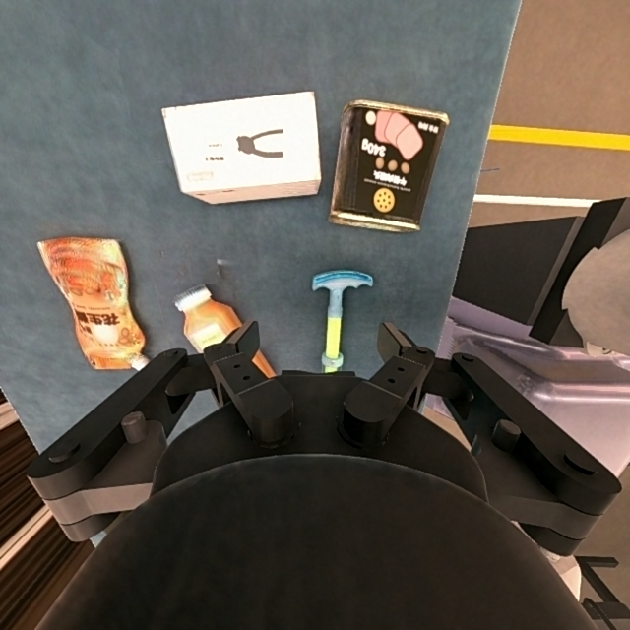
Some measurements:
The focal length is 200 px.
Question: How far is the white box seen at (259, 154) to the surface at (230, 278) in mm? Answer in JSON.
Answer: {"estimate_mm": 144}

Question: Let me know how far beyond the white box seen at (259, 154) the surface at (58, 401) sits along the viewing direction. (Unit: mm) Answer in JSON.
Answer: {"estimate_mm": 164}

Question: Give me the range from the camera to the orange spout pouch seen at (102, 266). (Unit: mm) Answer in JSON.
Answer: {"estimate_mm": 250}

